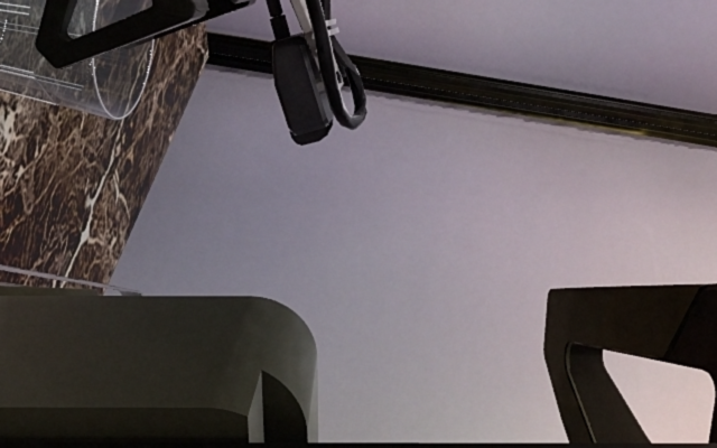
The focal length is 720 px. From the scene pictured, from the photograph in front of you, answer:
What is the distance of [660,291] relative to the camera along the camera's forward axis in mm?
94

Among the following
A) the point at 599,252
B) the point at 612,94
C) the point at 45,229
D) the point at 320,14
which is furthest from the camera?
the point at 612,94

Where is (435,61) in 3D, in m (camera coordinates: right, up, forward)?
(0.097, 0.206, 0.910)

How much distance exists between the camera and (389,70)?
915 mm

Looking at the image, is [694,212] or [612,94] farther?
[612,94]

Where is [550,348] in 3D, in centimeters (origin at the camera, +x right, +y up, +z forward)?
(3.8, -2.5, 14.1)

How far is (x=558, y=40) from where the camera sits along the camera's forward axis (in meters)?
0.864

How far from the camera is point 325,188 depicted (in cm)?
81.9

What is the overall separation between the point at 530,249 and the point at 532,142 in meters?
0.174

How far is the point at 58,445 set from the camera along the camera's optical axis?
0.045 m

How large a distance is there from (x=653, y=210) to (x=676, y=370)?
0.705 ft

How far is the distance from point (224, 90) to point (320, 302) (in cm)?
34.0

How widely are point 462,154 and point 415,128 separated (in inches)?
2.72

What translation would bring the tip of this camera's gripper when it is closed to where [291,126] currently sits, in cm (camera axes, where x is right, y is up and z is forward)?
(-2.6, 6.9, 21.0)

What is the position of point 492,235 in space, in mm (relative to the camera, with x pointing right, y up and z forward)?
(149, -13, 798)

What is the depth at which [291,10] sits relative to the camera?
88.1cm

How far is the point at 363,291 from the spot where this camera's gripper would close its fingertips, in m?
0.590

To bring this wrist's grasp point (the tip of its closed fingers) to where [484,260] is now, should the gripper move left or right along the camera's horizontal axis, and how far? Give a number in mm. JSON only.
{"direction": "right", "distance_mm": 143}

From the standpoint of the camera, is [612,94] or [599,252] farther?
[612,94]

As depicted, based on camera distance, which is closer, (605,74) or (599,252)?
(599,252)

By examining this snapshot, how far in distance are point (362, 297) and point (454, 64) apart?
0.351m

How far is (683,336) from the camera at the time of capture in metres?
0.090

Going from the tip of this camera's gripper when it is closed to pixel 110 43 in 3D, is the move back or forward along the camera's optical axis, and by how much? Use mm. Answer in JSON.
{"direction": "forward", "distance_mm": 167}

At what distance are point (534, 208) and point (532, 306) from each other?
5.41 inches

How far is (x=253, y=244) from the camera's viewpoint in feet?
2.487

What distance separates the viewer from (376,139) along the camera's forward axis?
879mm

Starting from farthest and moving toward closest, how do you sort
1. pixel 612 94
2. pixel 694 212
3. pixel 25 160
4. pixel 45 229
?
pixel 612 94 → pixel 694 212 → pixel 45 229 → pixel 25 160
